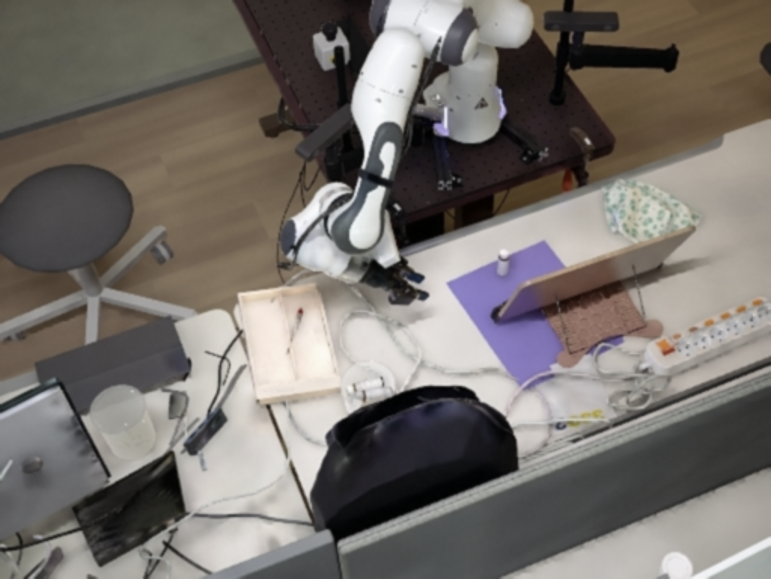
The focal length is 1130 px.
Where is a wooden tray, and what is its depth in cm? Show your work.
Position in the image: (318, 358)
Edges: (247, 350), (329, 335)
Apparent size = √((329 - 247)² + (350 - 335)²) = 83 px
Actual size ≈ 18.7 cm
Depth = focal length × actual size / apparent size = 1130 × 18.7 / 83 = 254.6 cm
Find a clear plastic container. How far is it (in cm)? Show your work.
Position in the image: (127, 447)
Edges: (111, 450), (153, 428)
Apparent size = √((153 - 111)² + (450 - 428)²) = 47 px
Actual size ≈ 9.3 cm
Depth = focal length × actual size / apparent size = 1130 × 9.3 / 47 = 223.6 cm
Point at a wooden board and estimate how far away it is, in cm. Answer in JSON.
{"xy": [586, 290], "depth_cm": 250.1}
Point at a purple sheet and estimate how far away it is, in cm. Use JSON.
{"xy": [523, 335], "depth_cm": 246.1}
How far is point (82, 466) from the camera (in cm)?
209.1
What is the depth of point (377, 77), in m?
2.09
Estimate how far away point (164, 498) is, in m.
2.23
